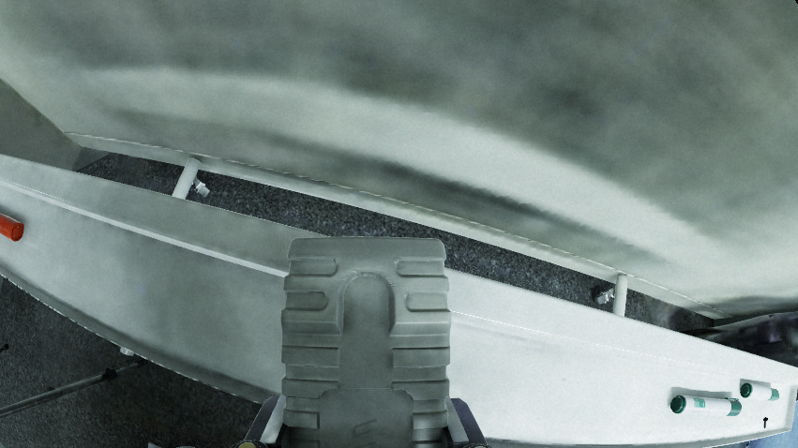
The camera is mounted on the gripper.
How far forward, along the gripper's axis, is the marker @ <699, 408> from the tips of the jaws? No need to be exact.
4 centimeters ahead.
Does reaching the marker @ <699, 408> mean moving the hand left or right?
Right, I think.
